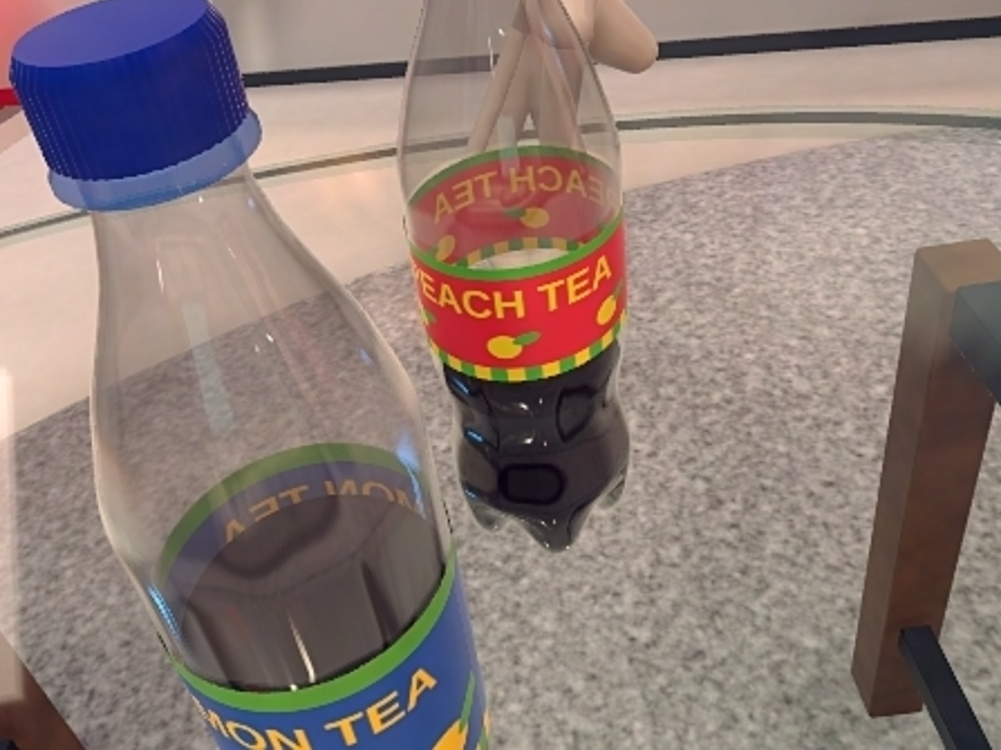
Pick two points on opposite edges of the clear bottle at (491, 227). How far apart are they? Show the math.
Physical span ≈ 6.0 cm
Opposite edges: (405, 238), (624, 211)
Span in pixels = √((624 − 405)² + (238 − 211)²) = 221 px
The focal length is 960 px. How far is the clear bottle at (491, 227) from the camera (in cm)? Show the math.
Distance = focal length × physical span / span in pixels = 960 × 6.0 / 221 = 26.1 cm
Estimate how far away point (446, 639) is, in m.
0.194
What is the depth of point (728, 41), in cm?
149.2
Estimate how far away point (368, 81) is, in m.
1.638
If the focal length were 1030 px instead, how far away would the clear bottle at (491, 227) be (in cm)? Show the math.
Distance = focal length × physical span / span in pixels = 1030 × 6.0 / 221 = 28.0 cm
